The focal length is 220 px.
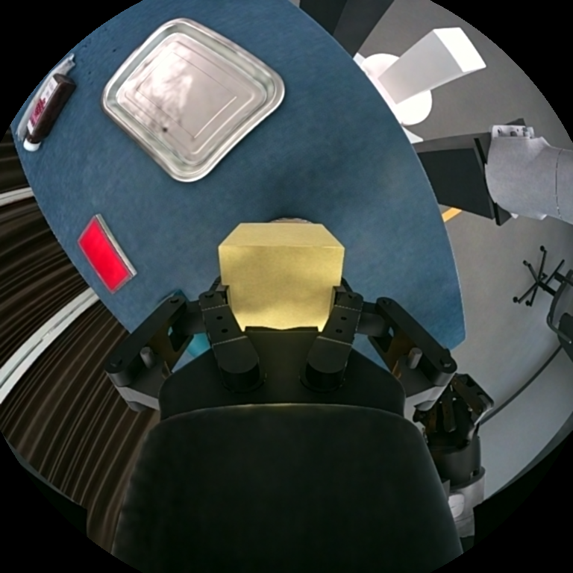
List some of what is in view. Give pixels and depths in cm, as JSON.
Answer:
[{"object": "silver tray", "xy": [239, 78], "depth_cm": 18.9}, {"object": "red flat box", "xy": [94, 247], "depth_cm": 26.7}]

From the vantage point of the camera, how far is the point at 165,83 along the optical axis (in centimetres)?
17.9

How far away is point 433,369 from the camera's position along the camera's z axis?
66 mm

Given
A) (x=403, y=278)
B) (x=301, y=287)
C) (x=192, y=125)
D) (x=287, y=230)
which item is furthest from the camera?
(x=403, y=278)

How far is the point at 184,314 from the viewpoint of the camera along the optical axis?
10.4 centimetres

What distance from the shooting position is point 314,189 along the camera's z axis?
0.863 feet

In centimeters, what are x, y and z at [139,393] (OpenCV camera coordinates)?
(-5.3, 3.9, 6.1)

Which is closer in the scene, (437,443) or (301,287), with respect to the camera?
(301,287)

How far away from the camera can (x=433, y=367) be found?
0.217ft

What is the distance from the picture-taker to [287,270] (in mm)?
122

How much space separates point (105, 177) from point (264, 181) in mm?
259

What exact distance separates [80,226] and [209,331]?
406mm

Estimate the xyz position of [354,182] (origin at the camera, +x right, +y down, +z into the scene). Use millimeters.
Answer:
(88, -136, 258)

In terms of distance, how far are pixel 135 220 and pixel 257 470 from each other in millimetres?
357

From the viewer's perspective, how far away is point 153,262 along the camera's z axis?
30.1 centimetres

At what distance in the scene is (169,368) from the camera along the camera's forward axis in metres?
0.09

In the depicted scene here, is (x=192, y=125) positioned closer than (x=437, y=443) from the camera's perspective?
No

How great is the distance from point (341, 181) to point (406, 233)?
0.413 feet
